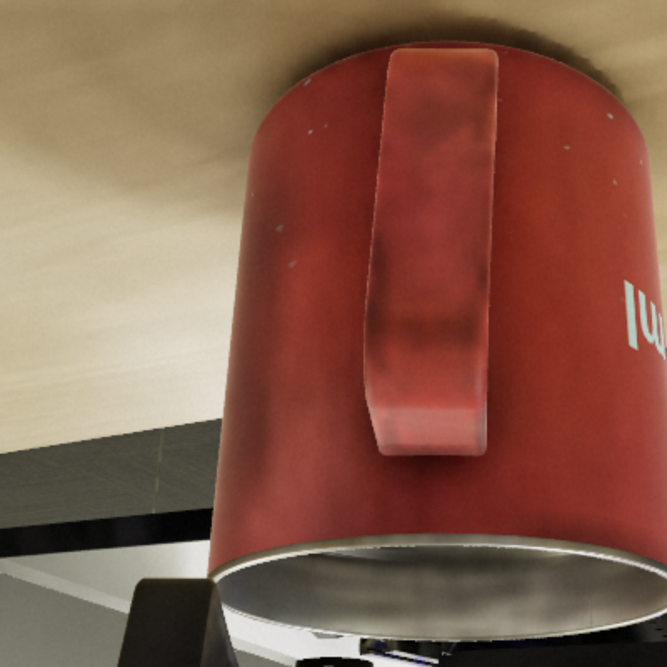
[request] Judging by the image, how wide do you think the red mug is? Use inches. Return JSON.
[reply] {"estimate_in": 3.0}
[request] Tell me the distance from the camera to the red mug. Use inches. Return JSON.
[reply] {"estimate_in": 5.5}
